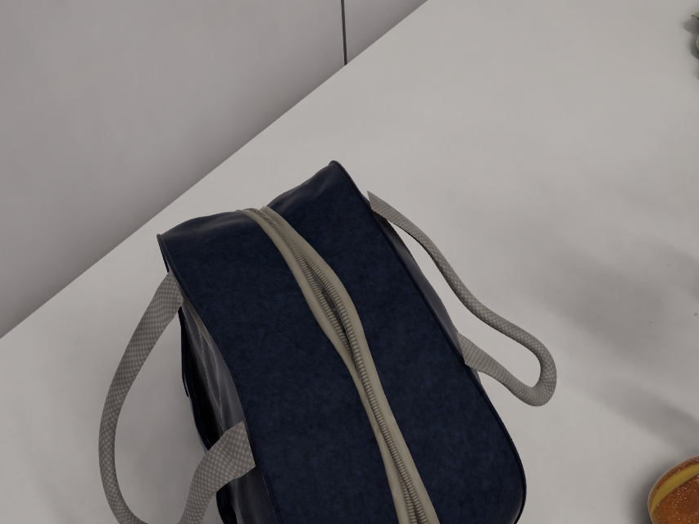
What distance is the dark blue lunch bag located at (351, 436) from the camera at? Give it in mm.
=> ~367 mm
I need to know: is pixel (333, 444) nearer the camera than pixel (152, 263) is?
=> yes
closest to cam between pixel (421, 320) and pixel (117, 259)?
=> pixel (421, 320)
